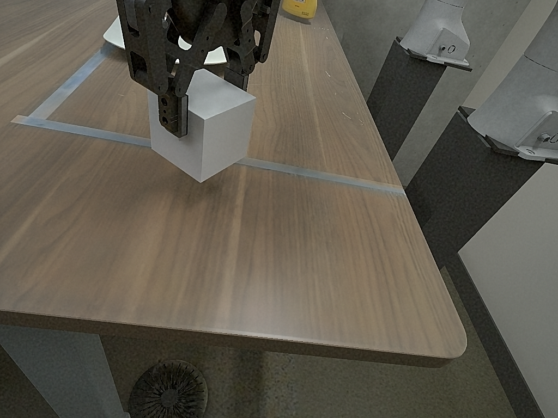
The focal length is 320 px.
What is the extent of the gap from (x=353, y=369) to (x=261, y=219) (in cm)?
101.8

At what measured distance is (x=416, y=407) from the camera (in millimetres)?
1098

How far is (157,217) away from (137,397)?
0.861m

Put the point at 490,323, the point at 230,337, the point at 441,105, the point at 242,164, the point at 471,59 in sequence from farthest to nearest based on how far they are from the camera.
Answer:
the point at 441,105 > the point at 471,59 > the point at 490,323 > the point at 242,164 > the point at 230,337

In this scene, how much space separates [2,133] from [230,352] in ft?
3.097

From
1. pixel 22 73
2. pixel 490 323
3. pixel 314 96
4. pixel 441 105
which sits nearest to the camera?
pixel 22 73

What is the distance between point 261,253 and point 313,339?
90 mm

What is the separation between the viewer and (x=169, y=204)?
0.323 metres

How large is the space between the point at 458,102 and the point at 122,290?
1.883 meters

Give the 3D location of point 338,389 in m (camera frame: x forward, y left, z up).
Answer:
(1.080, -0.198, -0.606)

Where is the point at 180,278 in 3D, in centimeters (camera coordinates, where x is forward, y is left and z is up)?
(26.8, 8.2, -5.8)

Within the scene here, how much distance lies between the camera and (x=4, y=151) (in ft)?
1.063

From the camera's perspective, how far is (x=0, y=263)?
24.3cm

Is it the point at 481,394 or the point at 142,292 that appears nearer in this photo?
the point at 142,292

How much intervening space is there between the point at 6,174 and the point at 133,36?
21.2cm

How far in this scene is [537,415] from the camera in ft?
3.561

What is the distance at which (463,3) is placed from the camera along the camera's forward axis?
90.4 cm

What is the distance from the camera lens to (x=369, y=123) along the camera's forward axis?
1.848ft

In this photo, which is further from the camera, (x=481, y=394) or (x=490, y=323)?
(x=490, y=323)

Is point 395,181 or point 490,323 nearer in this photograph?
point 395,181

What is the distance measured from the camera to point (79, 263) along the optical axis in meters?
0.257

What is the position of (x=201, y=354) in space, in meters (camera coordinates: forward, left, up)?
(1.063, 0.254, -0.478)

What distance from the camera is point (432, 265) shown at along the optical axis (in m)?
0.347
